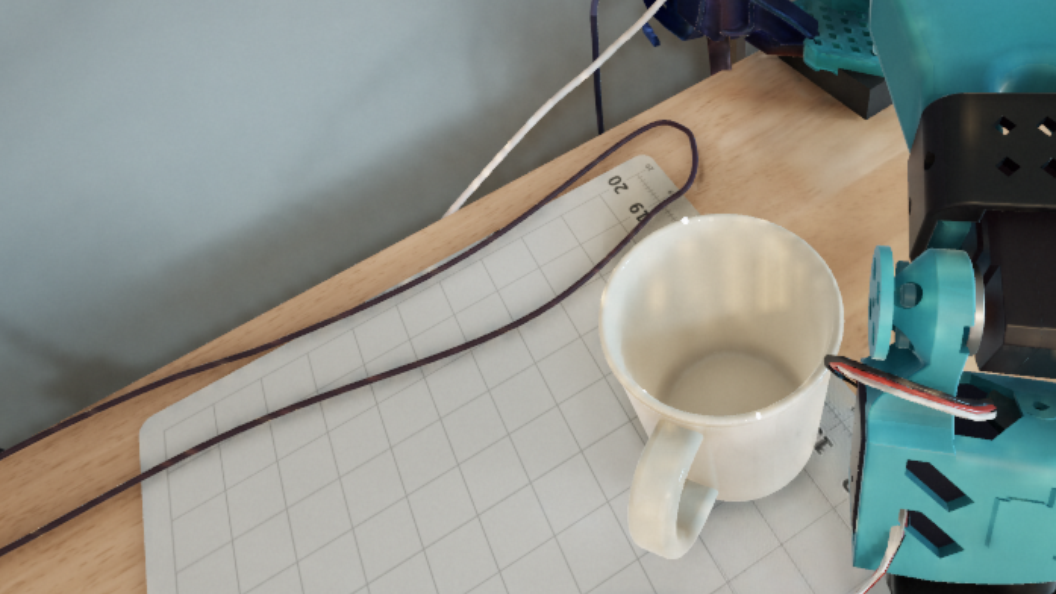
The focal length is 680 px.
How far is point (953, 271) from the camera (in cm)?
13.2
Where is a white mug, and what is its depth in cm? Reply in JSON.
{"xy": [699, 344], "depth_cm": 30.6}
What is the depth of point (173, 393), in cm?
35.9
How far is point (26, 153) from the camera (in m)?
0.375
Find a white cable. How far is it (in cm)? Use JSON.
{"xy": [582, 75], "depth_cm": 38.0}
